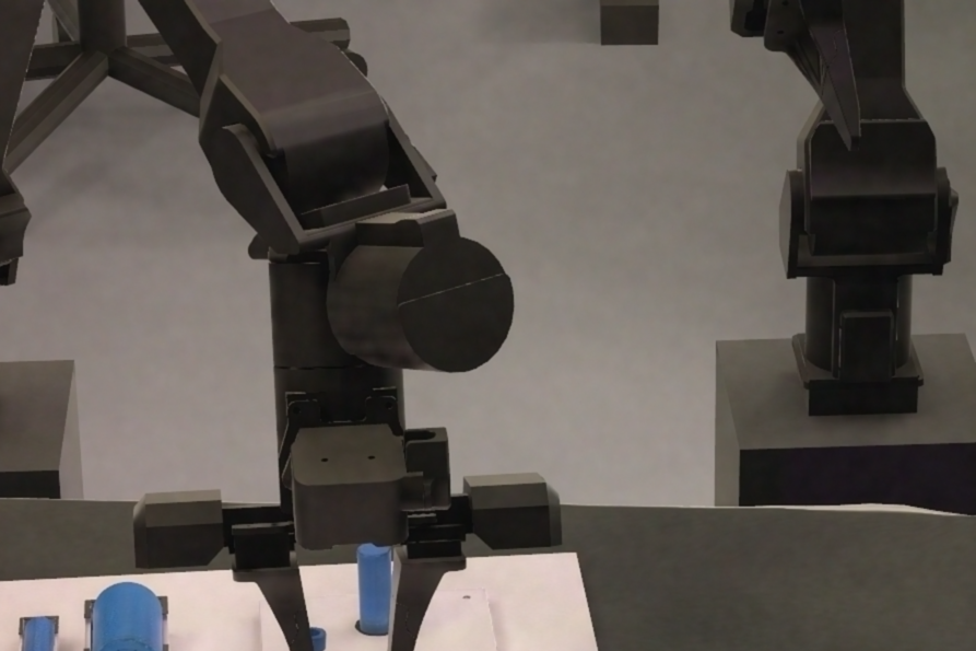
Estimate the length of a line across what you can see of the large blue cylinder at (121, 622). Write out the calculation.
True span ≈ 3.2 cm
Edge pixels: (93, 623), (161, 621)
Span in the image = sqrt((161 - 93)^2 + (623 - 621)^2) = 68 px
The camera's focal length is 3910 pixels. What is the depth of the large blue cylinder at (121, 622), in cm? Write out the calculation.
Depth = focal length * true span / span in the image = 3910 * 3.2 / 68 = 184.0 cm
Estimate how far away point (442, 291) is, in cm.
163.2
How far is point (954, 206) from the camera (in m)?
2.059
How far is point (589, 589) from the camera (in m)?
1.925
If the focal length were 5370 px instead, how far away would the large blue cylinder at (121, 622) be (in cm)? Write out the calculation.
Depth = focal length * true span / span in the image = 5370 * 3.2 / 68 = 252.7 cm
